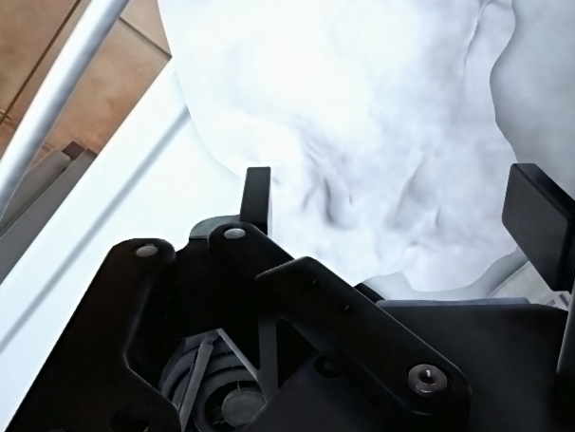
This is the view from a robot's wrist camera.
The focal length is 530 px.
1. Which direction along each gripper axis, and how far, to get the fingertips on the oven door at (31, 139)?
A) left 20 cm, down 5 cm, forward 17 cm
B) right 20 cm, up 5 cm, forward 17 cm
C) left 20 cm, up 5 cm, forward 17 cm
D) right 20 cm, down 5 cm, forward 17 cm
A
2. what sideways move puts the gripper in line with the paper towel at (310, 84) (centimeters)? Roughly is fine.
Left 2 cm
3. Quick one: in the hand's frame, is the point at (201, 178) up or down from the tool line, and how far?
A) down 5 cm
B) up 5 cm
A
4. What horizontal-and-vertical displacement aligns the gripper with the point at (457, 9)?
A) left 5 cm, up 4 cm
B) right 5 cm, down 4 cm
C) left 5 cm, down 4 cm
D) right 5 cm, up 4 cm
D
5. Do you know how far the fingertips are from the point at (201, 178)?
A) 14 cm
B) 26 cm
A
